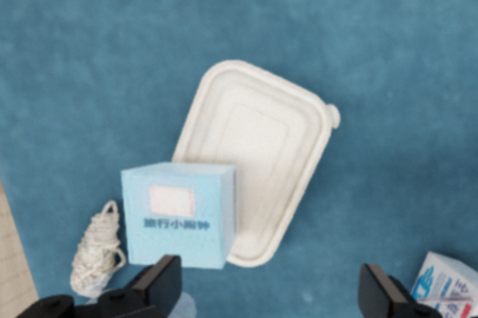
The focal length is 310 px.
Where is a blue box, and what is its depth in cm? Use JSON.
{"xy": [188, 197], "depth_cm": 21.8}
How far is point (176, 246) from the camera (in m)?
0.23
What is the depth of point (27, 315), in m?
0.09
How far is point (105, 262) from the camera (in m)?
0.36
